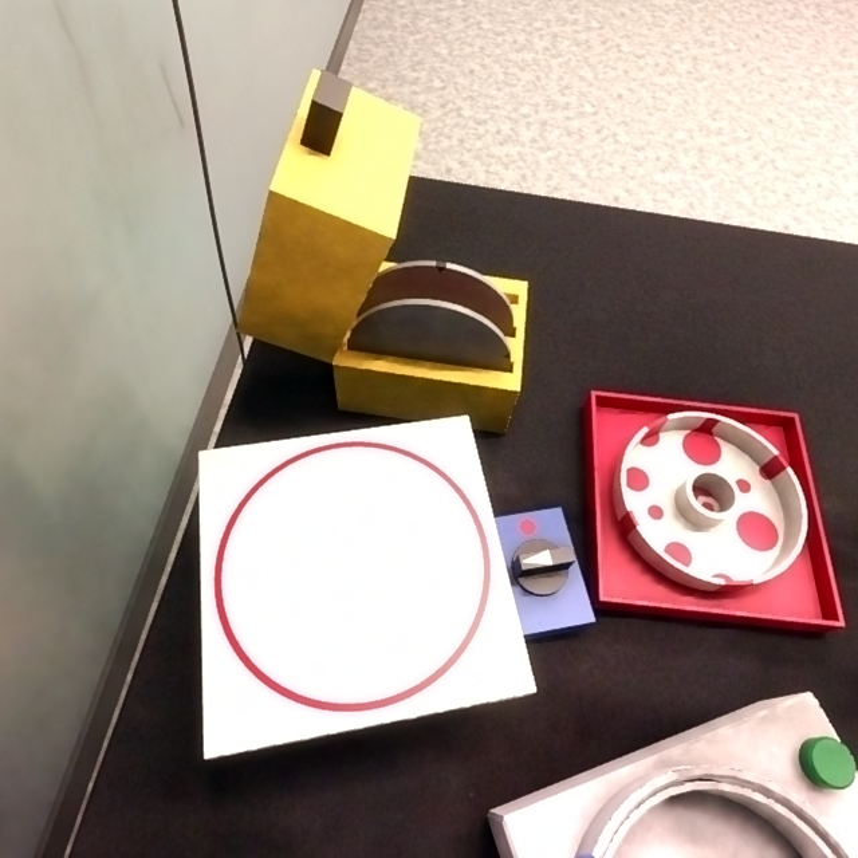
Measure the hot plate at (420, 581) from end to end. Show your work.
Real size ≈ 21.2 cm
Edges: (201, 605), (575, 555)
Size in pixels = √((575 − 201)² + (605 − 555)²) = 377 px
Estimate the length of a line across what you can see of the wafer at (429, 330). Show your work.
Real size ≈ 9.6 cm
Edges: (356, 320), (506, 341)
Size in pixels = √((506 − 356)² + (341 − 320)²) = 151 px
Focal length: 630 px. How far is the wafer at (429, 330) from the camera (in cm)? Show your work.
Depth = focal length × real size / size in pixels = 630 × 9.6 / 151 = 40.1 cm
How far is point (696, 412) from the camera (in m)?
0.476
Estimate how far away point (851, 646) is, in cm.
41.0
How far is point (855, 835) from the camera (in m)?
0.310
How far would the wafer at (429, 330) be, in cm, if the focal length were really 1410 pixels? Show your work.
Depth = focal length × real size / size in pixels = 1410 × 9.6 / 151 = 89.6 cm
